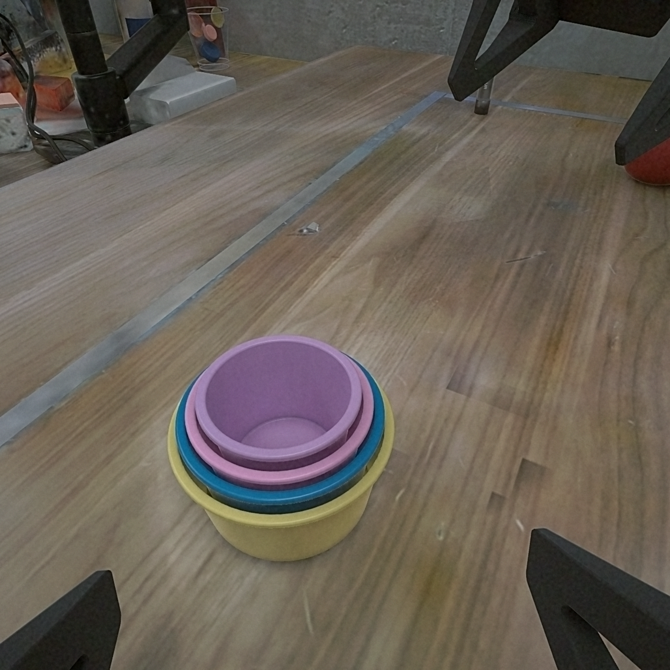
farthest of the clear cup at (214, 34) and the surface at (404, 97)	The clear cup at (214, 34).
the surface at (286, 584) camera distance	197 millimetres.
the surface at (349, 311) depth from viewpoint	329 millimetres.
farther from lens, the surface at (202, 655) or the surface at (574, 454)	The surface at (574, 454).
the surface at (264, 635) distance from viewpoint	184 millimetres.
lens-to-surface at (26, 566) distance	203 millimetres.
